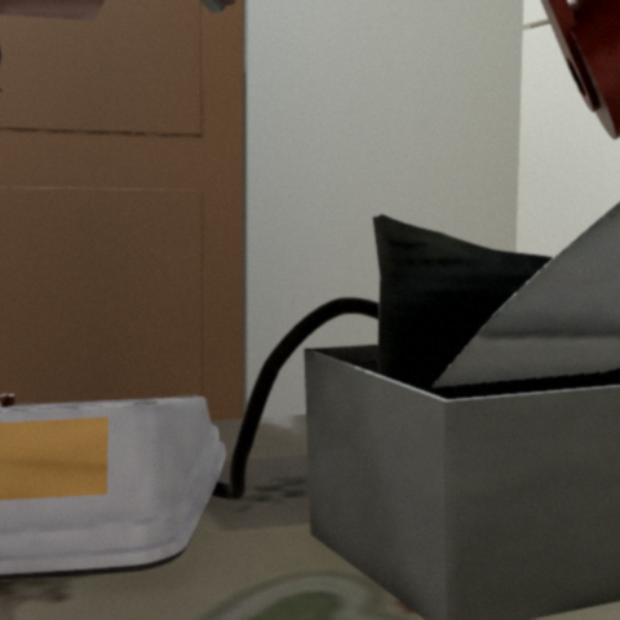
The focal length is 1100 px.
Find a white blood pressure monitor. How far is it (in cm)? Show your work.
Position in the image: (114, 492)
Opposite edges: (75, 403), (86, 575)
Size in pixels = sqrt((86 - 75)^2 + (575 - 403)^2) = 172 px
Actual size ≈ 5.8 cm
Depth = focal length * actual size / size in pixels = 1100 * 5.8 / 172 = 37.1 cm
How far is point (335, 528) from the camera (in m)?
0.393
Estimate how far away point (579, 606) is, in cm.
34.7
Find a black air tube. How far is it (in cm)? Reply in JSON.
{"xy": [248, 432], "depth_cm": 40.8}
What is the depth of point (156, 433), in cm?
37.8
